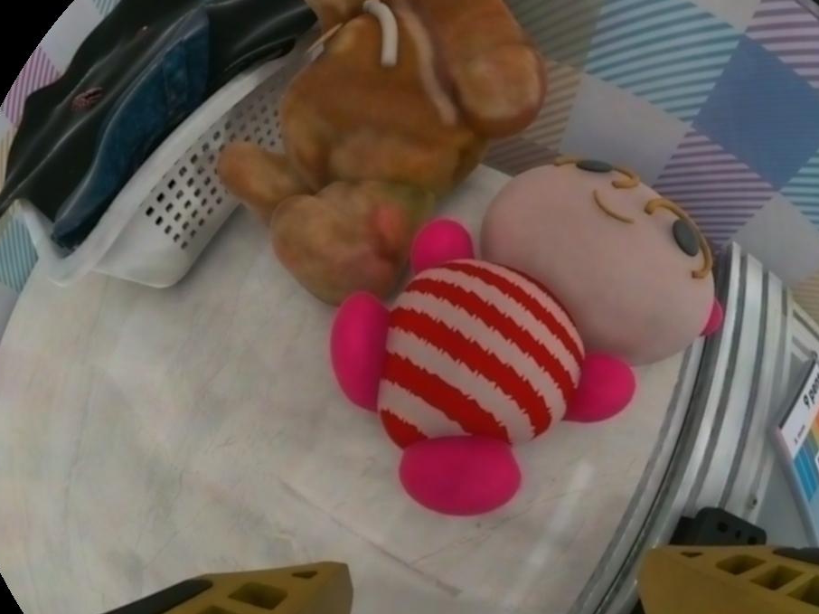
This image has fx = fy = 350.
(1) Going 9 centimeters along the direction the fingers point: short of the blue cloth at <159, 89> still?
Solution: no
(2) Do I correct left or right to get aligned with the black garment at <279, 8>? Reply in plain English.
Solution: Compared with the jaws, the black garment at <279, 8> is off to the left.
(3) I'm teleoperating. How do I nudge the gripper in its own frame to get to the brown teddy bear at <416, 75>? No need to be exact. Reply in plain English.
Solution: The move that takes the tool tip to the brown teddy bear, in its own frame, is 3 centimeters left, 18 centimeters up and 9 centimeters forward.
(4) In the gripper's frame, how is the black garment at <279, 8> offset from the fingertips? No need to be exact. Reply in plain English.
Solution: The hand-frame displacement from the fingertips to the black garment at <279, 8> is 13 centimeters left, 28 centimeters up and 11 centimeters forward.
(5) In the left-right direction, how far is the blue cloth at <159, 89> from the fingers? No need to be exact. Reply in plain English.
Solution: The lateral offset of the blue cloth at <159, 89> from the gripper fingertips is 17 centimeters left.
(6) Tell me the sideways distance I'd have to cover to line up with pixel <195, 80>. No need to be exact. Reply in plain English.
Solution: The sideways correction needed to align the end effector with pixel <195, 80> is 15 centimeters left.
